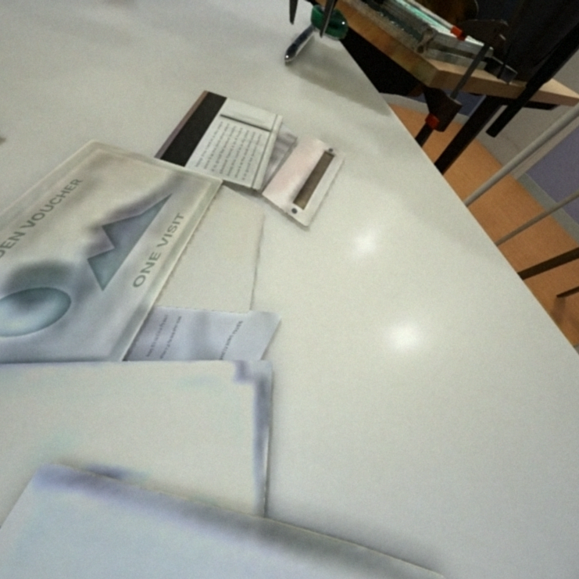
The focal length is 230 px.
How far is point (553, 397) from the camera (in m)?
0.101
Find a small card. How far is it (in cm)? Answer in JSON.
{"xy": [305, 169], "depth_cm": 13.3}
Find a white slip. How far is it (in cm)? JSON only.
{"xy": [205, 261], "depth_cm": 8.5}
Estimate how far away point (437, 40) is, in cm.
45.9
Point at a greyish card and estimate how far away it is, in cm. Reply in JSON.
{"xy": [286, 141], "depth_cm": 14.3}
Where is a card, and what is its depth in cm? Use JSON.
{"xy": [213, 137], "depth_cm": 12.4}
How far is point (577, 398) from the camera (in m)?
0.105
